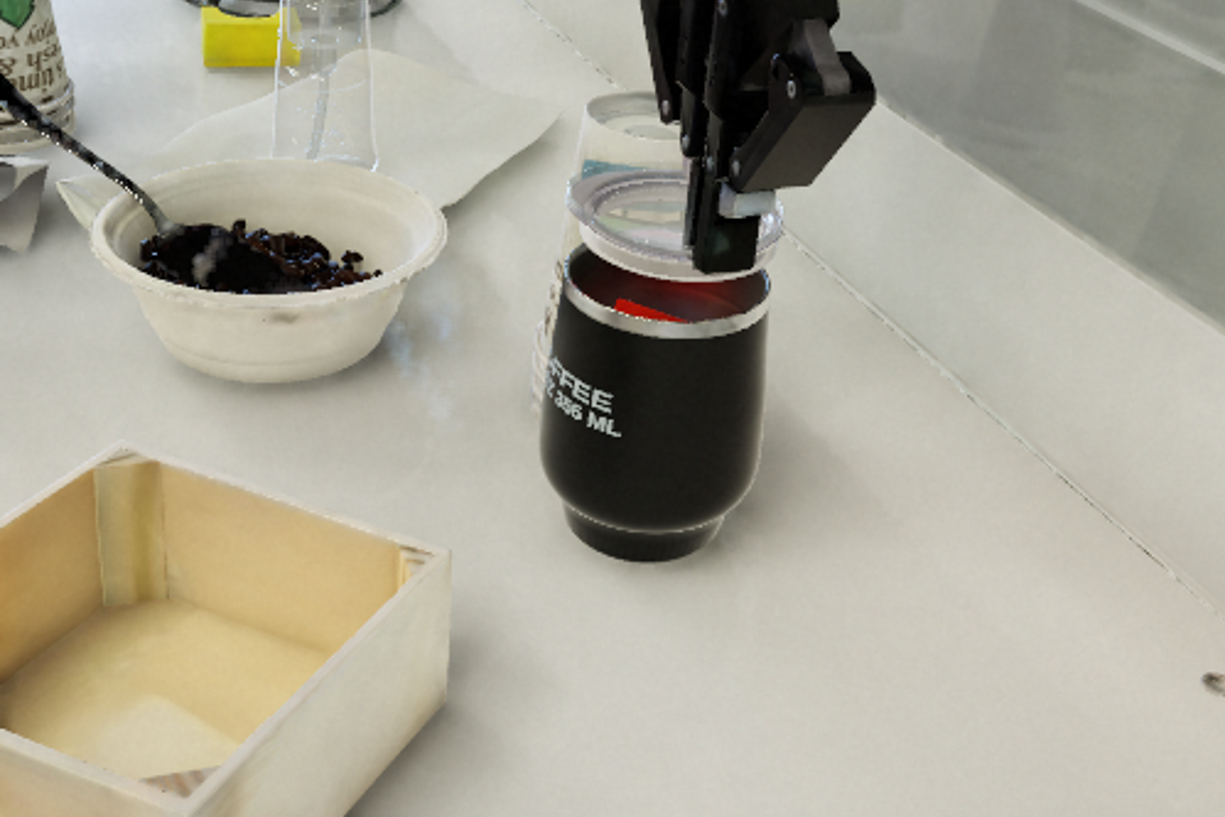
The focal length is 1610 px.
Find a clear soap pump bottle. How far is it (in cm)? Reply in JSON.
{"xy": [332, 121], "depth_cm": 89.0}
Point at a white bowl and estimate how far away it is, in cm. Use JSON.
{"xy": [394, 231], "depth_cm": 79.2}
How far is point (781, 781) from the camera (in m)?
0.545
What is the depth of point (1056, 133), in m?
0.742
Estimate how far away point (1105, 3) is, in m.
0.704
